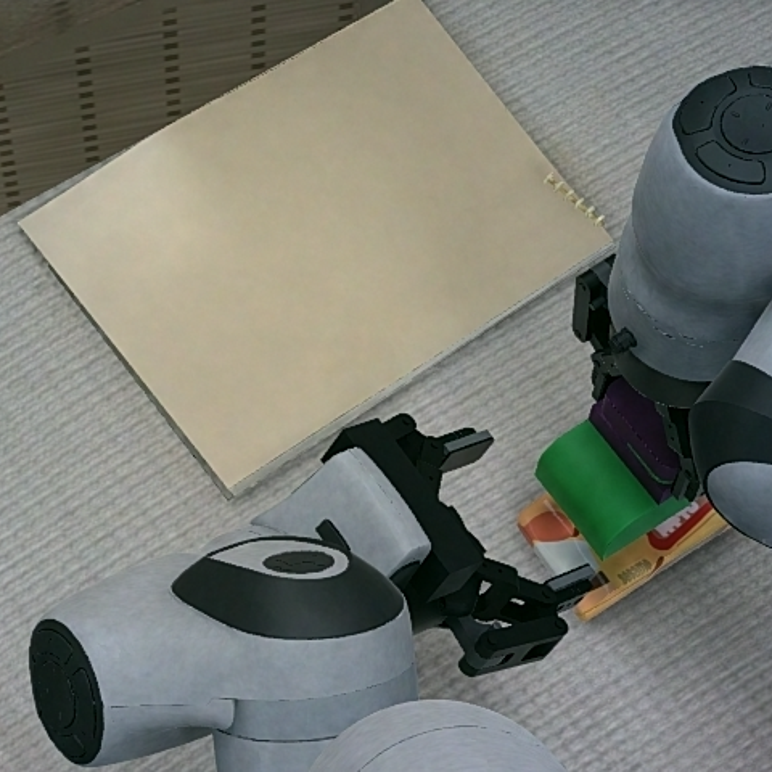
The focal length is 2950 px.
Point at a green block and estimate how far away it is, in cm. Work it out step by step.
Location: (607, 510)
Opposite edges: (567, 431), (646, 532)
Size in pixels = sqrt((646 - 567)^2 + (532 - 431)^2) = 128 px
Actual size: about 7.1 cm
Distance from the camera = focal length * actual size / size in pixels = 2950 * 7.1 / 128 = 163.6 cm
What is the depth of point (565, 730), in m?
1.665
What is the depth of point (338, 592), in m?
1.303
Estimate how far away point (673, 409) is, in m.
1.505
